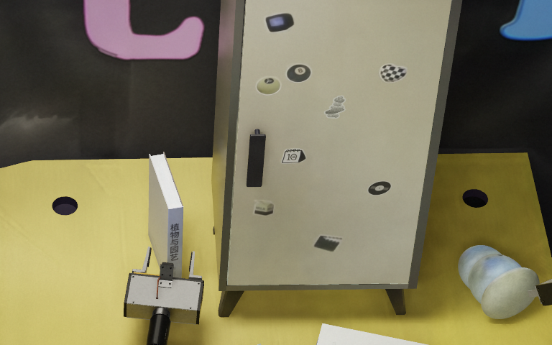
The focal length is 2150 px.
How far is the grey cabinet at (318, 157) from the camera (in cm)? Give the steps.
Real size ≈ 46.4 cm
Edges: (212, 152), (436, 163)
Size in pixels = √((436 − 212)² + (163 − 152)²) = 224 px
Depth = focal length × real size / size in pixels = 2150 × 46.4 / 224 = 445.4 cm
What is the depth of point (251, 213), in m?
4.22
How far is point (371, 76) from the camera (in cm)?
397.6
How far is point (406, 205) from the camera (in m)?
4.23
